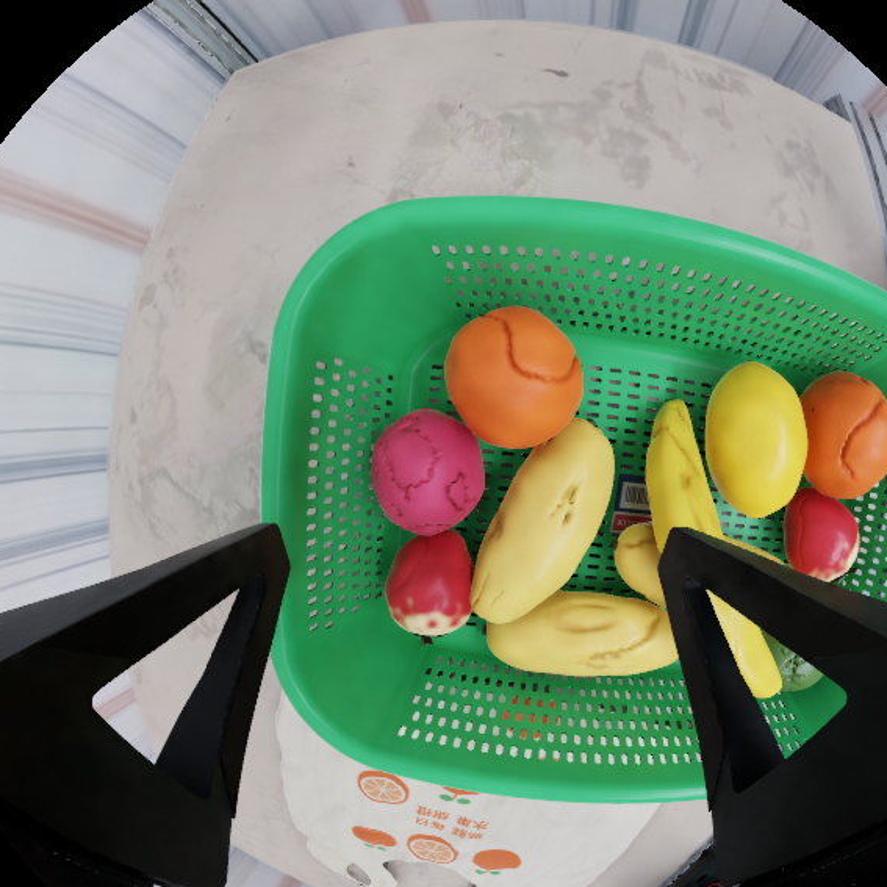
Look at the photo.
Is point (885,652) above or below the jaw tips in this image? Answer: Below
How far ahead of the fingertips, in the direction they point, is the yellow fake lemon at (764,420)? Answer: 8.3 cm
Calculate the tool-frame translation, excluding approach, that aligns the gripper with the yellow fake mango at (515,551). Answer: Right by 2.1 cm, down by 6.7 cm
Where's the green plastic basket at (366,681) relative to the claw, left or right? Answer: Left
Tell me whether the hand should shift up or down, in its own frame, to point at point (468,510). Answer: Down
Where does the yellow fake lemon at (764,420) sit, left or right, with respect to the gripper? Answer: Right
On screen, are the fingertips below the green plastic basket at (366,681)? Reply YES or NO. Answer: NO
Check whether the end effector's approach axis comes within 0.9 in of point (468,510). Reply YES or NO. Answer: NO
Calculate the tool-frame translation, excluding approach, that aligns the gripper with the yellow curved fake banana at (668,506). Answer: Right by 9.1 cm, down by 3.6 cm
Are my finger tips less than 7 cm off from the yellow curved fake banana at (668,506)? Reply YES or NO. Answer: NO
